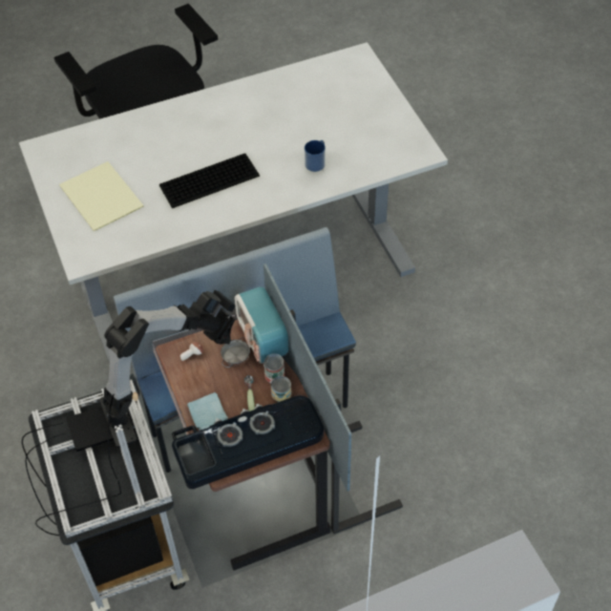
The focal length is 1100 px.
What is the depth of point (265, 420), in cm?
350.1
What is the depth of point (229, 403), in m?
3.601
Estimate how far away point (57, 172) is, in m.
4.201
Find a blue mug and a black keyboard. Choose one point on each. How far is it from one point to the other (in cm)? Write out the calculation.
Blue mug: pixel (313, 148), depth ≈ 417.9 cm
Black keyboard: pixel (241, 174), depth ≈ 415.6 cm
Offset in the image plane ≈ 29.3 cm
Depth offset = 417.9 − 415.6 = 2.3 cm
Distance = √(offset in the image plane² + depth offset²) = √(29.3² + 2.3²) = 29.4 cm
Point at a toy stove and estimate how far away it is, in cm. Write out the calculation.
Pixel: (198, 452)
Edges: (177, 462), (316, 411)
Apparent span = √((316 − 177)² + (462 − 411)²) = 148 px
Real span ≈ 47.0 cm
Distance from the camera = focal length × real span ÷ apparent span = 1100 × 47.0 ÷ 148 = 349.3 cm
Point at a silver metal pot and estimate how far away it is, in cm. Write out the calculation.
Pixel: (234, 349)
Edges: (221, 357), (250, 349)
Apparent span = √((250 − 221)² + (357 − 349)²) = 30 px
Real span ≈ 10.1 cm
Distance from the camera = focal length × real span ÷ apparent span = 1100 × 10.1 ÷ 30 = 370.3 cm
